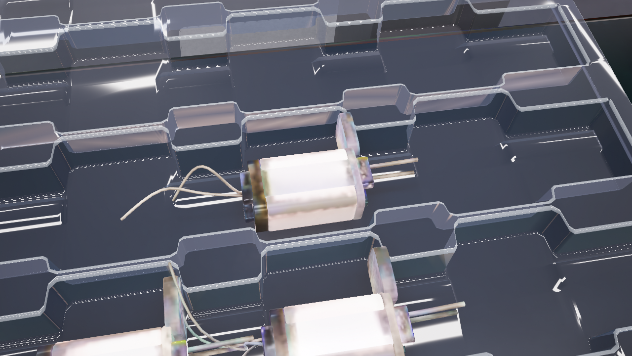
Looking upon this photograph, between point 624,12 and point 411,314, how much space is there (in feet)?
4.777

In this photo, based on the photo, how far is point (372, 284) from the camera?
0.212 meters

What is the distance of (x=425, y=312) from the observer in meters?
0.195

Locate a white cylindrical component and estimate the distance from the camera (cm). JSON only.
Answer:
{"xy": [382, 331], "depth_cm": 18.7}

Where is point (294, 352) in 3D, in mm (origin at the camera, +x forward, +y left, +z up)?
(182, 7, -55)

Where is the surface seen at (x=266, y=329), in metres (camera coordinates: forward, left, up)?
(0.185, 0.016, -0.048)

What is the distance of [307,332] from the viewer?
186 millimetres

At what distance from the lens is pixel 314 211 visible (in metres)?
0.212

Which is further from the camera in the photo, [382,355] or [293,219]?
[293,219]

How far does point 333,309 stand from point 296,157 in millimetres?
59

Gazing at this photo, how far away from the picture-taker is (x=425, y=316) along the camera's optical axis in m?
0.204

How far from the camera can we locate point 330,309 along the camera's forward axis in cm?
19.0

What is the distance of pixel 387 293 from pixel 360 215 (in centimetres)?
3.6

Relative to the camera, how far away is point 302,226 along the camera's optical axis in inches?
8.69

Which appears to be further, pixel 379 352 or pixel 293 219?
pixel 293 219

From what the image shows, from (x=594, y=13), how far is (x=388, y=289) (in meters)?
1.413

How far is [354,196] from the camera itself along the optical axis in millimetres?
212
